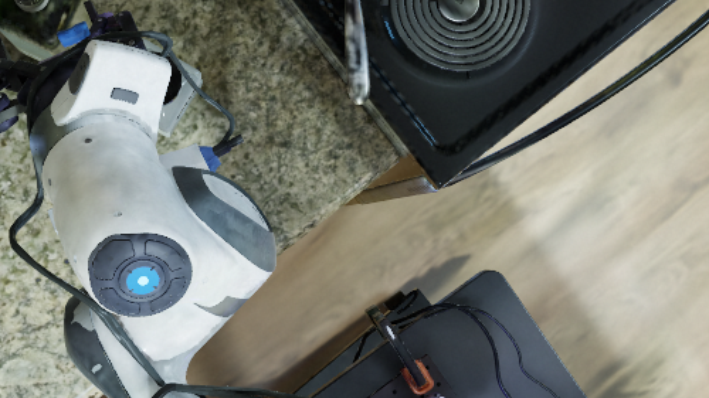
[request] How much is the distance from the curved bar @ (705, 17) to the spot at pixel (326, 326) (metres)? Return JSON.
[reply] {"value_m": 1.08}
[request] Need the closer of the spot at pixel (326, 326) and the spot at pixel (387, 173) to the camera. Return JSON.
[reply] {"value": "spot at pixel (387, 173)"}
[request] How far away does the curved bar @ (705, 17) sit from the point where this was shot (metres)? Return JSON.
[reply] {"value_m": 1.54}
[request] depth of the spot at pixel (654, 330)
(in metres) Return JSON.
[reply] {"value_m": 2.45}
